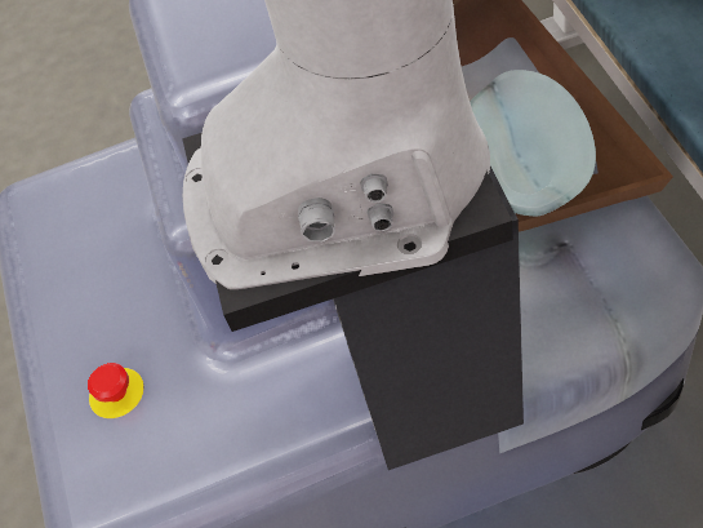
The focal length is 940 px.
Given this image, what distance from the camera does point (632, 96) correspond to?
0.75m

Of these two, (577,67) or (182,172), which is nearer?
(182,172)

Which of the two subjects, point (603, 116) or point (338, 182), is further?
point (603, 116)

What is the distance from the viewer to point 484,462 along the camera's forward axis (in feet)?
3.37

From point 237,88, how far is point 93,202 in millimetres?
602

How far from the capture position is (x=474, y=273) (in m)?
0.69

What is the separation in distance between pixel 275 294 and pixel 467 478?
0.50 meters

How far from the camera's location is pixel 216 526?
942 millimetres

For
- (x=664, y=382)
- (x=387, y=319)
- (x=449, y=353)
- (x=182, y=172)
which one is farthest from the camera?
(x=664, y=382)

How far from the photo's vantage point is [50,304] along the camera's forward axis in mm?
1101

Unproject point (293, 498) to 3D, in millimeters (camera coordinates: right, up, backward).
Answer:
(-58, -234, -949)

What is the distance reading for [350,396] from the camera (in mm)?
970

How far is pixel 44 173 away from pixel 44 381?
31.6cm

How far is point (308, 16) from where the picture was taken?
510 mm

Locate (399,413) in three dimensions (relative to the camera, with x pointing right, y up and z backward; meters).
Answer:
(0.042, -0.132, -0.835)

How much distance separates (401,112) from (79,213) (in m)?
0.71

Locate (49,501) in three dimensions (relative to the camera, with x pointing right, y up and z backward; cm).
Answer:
(-30.4, -23.9, -96.9)

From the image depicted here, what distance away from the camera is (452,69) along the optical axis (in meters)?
0.58

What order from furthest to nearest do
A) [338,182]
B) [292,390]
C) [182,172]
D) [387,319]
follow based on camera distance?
[292,390] → [182,172] → [387,319] → [338,182]

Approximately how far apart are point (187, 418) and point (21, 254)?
0.33 m

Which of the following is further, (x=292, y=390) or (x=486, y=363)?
(x=292, y=390)

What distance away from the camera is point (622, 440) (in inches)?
44.37

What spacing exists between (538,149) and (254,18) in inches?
16.84
